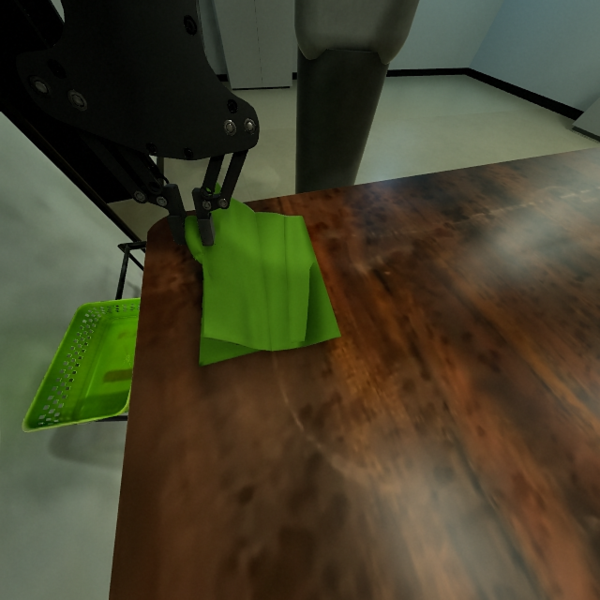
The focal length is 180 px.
Prompt: Can you tell how far the green plastic basket located at (97, 393) is from the camera in centimeters? No need to be exact.
Response: ~42 cm.

Prompt: how far away is the black metal rack located at (124, 246) from the camera in this shot
I need it in centimeters. No need to be exact.
Response: ~65 cm.

Prompt: the depth at the green cloth located at (269, 307) in centimeters? No need to be exact.
Response: ~17 cm.

Prompt: what depth is point (375, 91) at
I need it in centimeters. No need to be exact.
Response: ~33 cm.

